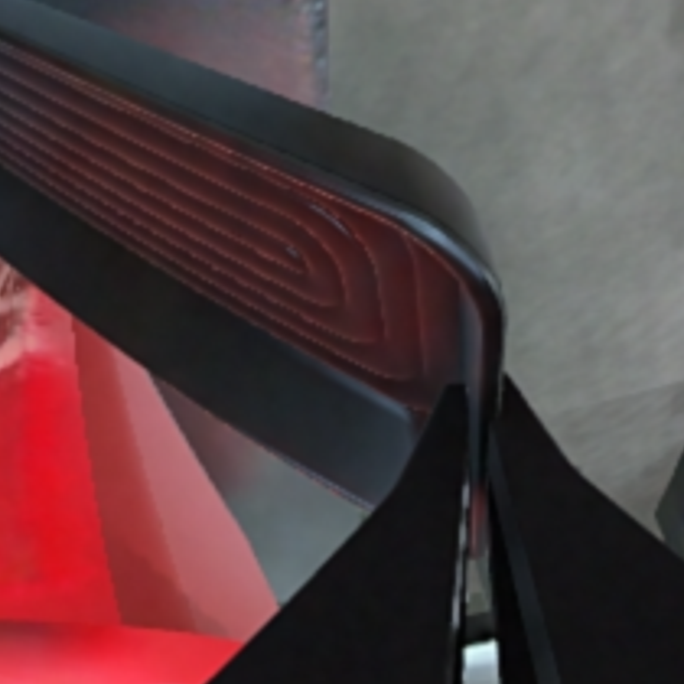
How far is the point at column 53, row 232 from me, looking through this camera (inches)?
7.9in
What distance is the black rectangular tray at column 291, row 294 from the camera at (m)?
0.145m
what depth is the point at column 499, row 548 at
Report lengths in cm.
9.9cm
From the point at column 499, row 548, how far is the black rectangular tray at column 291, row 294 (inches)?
2.6in
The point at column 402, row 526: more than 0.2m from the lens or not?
no
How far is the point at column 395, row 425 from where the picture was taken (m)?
0.156m
